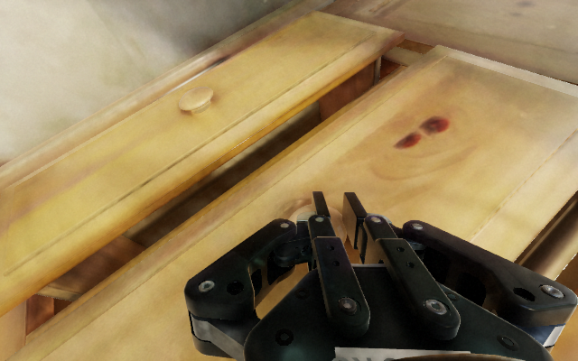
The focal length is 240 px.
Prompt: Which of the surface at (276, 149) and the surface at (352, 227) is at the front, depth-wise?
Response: The surface at (352, 227)

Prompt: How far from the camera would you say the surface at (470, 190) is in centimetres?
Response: About 18.0cm

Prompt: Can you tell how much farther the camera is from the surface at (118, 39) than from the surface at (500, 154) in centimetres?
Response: About 22.4cm

